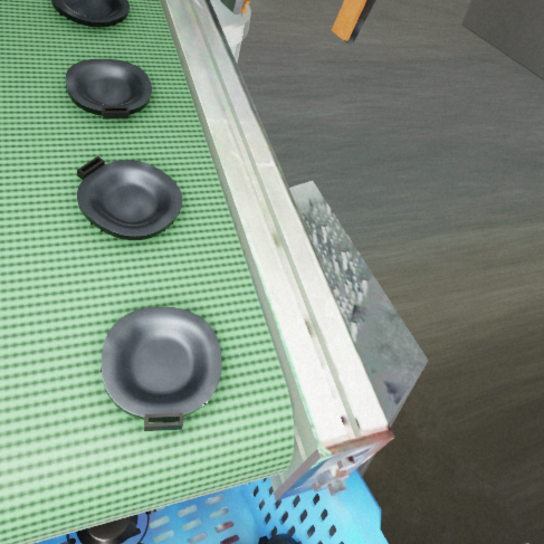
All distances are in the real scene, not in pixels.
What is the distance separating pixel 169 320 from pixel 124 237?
6.2cm

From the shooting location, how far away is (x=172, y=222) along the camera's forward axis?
0.36 metres

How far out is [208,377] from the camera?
302 mm

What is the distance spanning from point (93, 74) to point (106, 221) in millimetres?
151

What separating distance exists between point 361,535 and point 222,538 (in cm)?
14.0

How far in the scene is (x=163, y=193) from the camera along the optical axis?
369 mm

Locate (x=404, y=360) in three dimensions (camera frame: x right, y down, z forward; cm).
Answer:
(19.9, 13.0, 85.8)

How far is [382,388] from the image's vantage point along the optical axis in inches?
32.07

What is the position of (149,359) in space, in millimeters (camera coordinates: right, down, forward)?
(-65, 45, 307)

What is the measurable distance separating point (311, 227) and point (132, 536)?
67.6cm

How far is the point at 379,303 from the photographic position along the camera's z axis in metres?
0.93

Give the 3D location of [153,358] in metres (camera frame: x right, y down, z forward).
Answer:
(-0.063, 0.045, 0.308)

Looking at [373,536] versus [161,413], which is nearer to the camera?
[161,413]

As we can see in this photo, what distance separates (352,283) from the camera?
0.96m

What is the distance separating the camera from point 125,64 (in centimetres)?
43.1

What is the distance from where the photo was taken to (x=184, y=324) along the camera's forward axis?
0.32 meters

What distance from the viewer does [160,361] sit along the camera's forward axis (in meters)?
0.31

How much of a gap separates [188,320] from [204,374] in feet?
0.11

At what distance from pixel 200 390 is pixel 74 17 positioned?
0.34m
